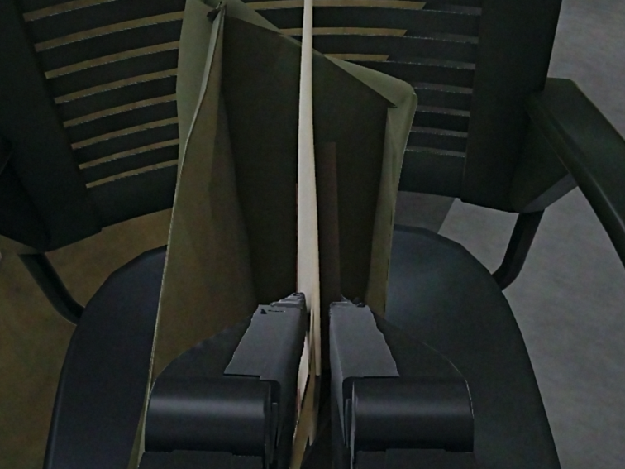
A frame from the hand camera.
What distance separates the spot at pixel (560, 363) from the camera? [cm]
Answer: 125.3 cm
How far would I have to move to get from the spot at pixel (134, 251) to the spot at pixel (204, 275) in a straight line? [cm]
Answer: 66.2 cm
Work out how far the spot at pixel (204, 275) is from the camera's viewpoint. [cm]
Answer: 27.8 cm
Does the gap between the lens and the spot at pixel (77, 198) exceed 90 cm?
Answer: no
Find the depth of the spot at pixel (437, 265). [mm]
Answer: 696 mm
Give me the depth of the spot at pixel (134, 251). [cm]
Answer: 90.5 cm
